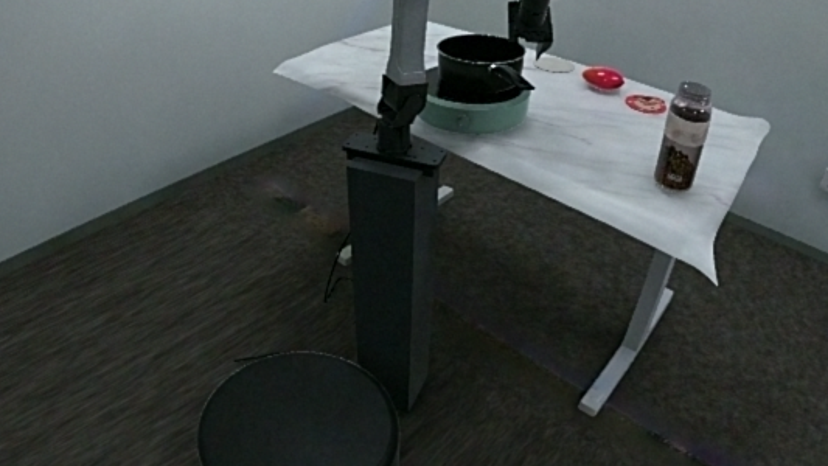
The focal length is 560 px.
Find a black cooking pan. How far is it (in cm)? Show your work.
Location: (473, 53)
Endpoints: (438, 63), (523, 63)
Span in pixels = 523 - 438 = 85 px
Real span ≈ 18.4 cm
Distance from the camera = focal length * real span / span in pixels = 560 * 18.4 / 85 = 121.2 cm
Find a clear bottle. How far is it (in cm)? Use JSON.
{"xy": [673, 174], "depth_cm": 93.3}
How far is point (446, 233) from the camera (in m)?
2.058
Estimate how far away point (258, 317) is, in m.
1.697
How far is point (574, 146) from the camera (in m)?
1.116
